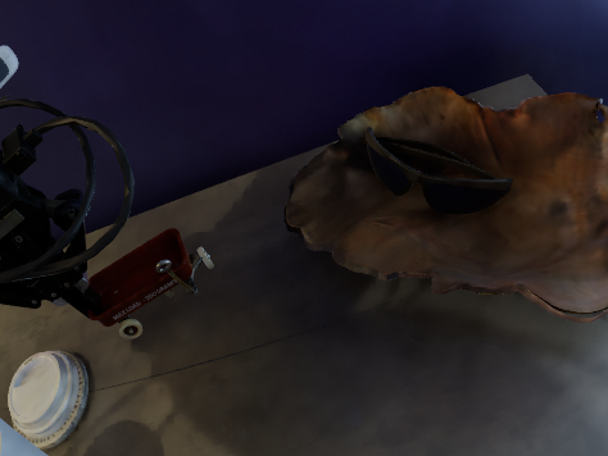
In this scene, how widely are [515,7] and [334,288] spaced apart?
369 millimetres

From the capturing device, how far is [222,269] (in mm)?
475

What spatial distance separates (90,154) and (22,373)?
0.309m

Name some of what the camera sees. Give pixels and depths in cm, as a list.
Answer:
- dark sunglasses [445,188]: 38.0 cm
- red toy cart [131,290]: 42.1 cm
- white round disc [48,443]: 39.8 cm

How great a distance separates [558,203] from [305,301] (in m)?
0.223

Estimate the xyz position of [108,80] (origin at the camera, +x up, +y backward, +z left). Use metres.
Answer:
(0.144, -0.495, 0.212)

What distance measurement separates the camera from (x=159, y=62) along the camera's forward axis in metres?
0.490

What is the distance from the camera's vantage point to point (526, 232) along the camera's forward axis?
371 millimetres

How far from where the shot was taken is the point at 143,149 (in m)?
0.559

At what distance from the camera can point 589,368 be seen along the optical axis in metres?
0.289

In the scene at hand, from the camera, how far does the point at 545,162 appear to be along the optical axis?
1.307 ft

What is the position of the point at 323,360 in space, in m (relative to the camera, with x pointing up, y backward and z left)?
(-0.100, -0.375, -0.012)

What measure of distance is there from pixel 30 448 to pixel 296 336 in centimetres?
22.9

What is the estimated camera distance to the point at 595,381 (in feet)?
0.923

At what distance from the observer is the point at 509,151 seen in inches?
16.33
